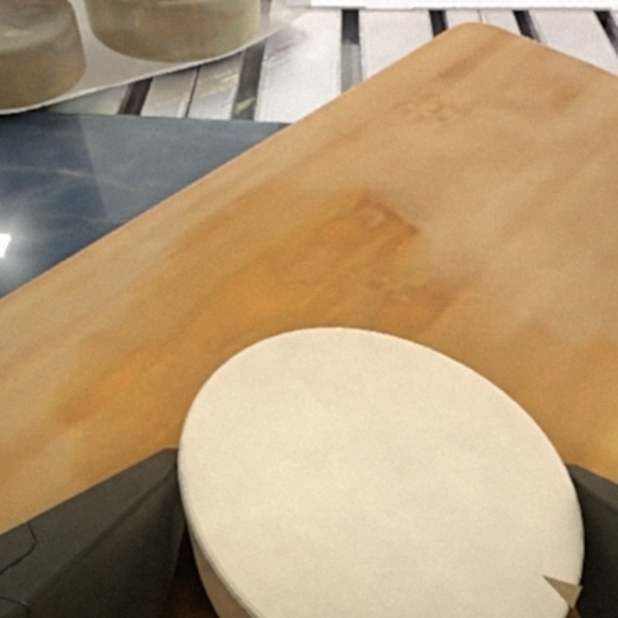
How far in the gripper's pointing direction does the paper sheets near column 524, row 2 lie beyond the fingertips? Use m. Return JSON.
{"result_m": 0.231}
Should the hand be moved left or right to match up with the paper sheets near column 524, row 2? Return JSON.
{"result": "right"}
